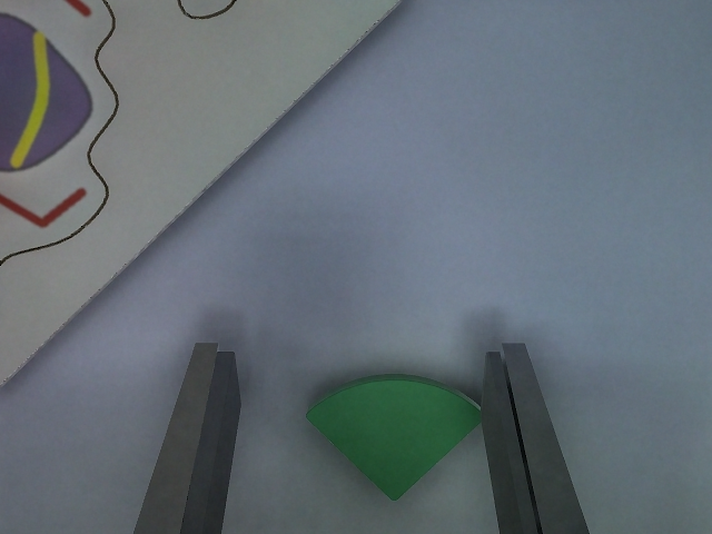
width of the green curved tile? Answer in a sentence. A gripper closing on the green curved tile needs an opening of about 2.3 cm.
distance camera the green curved tile
Answer in a sentence. The distance between the lens and the green curved tile is 15.8 cm.
